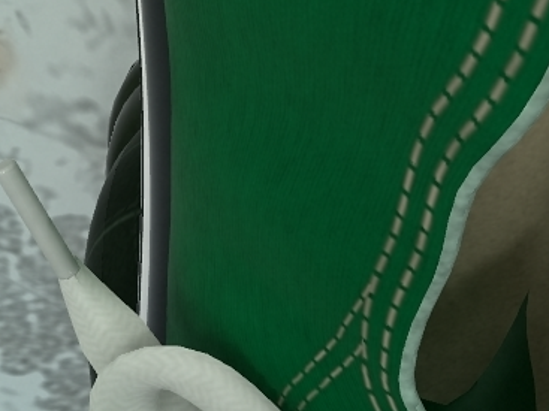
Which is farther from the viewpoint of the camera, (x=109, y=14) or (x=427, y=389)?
(x=109, y=14)

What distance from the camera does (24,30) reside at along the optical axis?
300 mm

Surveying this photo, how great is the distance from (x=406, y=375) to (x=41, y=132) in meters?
0.228

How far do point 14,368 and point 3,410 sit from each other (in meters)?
0.022

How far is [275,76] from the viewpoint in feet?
0.336

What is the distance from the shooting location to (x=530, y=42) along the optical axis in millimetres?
72

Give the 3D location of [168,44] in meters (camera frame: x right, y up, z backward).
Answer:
(-0.011, 0.017, -0.122)

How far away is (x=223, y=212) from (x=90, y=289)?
0.019 meters

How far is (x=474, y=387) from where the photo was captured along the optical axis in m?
0.135

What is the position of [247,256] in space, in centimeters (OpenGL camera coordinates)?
(-0.3, -0.5, -12.2)

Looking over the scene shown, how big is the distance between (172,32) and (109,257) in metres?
0.118

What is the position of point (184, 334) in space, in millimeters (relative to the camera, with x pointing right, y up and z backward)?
(-11, -17, -147)

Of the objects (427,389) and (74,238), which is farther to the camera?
(74,238)

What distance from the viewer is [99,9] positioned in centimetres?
29.3

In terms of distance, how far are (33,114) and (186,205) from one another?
0.194 meters

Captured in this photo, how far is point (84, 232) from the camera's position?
0.340 metres

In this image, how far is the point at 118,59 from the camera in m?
0.301

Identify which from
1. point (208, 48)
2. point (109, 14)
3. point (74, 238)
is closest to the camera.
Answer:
point (208, 48)

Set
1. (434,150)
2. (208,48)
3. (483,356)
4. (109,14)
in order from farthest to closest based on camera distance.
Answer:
(109,14) → (483,356) → (208,48) → (434,150)

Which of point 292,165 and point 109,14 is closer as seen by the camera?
point 292,165

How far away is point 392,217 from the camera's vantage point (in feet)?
0.318

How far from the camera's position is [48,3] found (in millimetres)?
294
